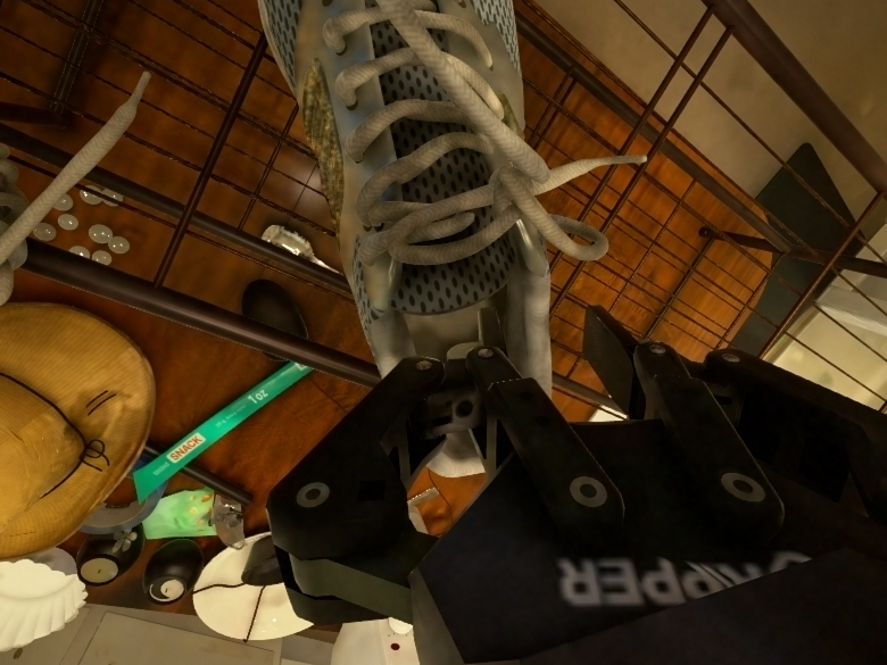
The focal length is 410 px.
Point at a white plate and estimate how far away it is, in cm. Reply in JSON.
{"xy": [235, 616], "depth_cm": 64.1}
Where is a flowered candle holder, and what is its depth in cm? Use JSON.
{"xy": [99, 549], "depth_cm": 51.3}
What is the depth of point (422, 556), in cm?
7.1
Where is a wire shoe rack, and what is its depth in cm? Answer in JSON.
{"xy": [788, 67], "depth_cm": 24.6}
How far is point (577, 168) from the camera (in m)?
0.12
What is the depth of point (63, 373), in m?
0.44
